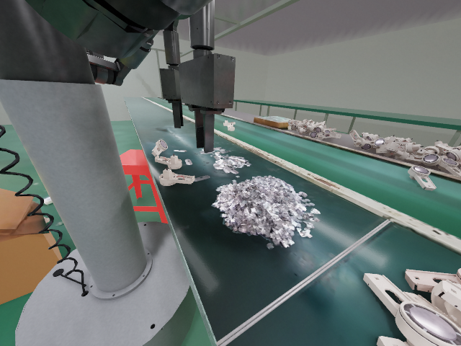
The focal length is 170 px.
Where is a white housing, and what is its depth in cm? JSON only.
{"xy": [171, 180], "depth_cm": 42.6}
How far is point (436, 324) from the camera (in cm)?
15.6
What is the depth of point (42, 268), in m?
0.749
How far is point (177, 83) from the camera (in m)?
0.533
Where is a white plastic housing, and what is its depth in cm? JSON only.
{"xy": [421, 174], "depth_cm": 49.7}
